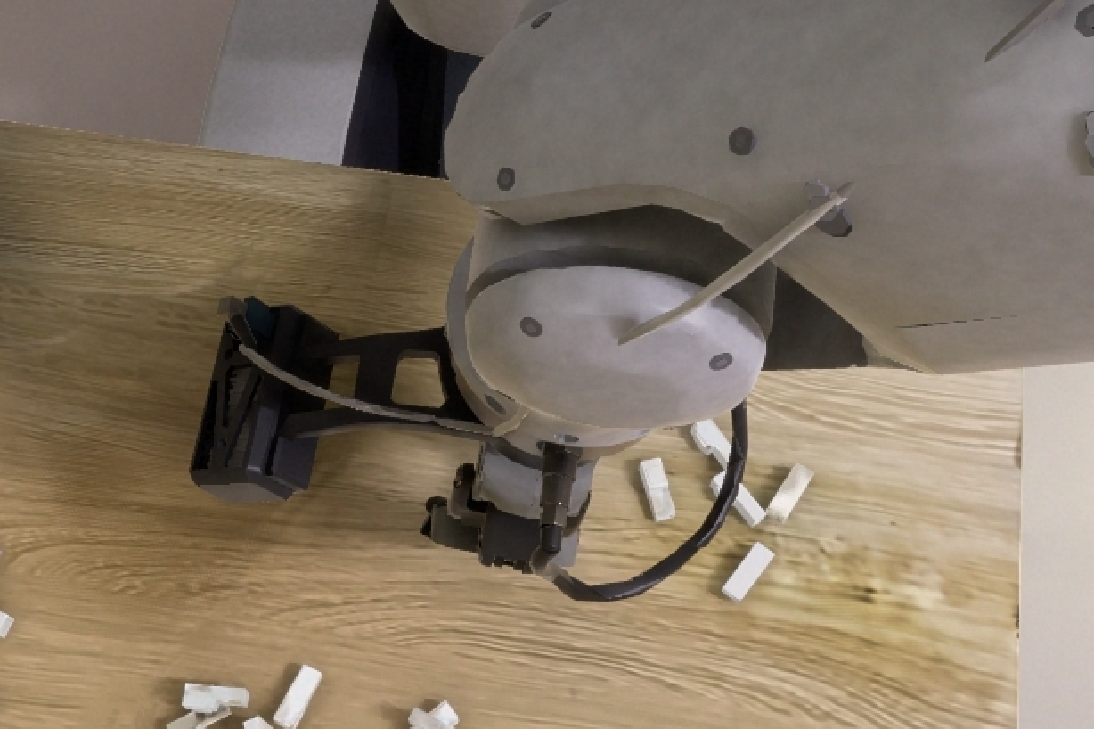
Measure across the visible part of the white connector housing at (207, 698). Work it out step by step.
True size ≈ 2.7 cm
Endpoints: (183, 698), (249, 698)
Size in pixels = 249 - 183 = 66 px
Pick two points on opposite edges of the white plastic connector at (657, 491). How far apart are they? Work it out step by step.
True size ≈ 2.7 cm
Endpoints: (648, 459), (665, 518)
Size in pixels = sqrt((665 - 648)^2 + (518 - 459)^2) = 61 px
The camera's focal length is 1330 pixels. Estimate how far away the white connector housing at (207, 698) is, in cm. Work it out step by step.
Distance = focal length * true size / size in pixels = 1330 * 2.7 / 66 = 54.4 cm
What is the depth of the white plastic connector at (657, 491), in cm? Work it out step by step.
Distance = focal length * true size / size in pixels = 1330 * 2.7 / 61 = 58.9 cm
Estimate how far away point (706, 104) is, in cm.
25.8
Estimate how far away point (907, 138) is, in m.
0.227
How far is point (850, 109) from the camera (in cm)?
23.5
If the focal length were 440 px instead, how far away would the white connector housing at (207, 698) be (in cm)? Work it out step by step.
Distance = focal length * true size / size in pixels = 440 * 2.7 / 66 = 18.0 cm
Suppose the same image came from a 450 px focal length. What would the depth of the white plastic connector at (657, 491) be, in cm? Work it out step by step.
Distance = focal length * true size / size in pixels = 450 * 2.7 / 61 = 19.9 cm
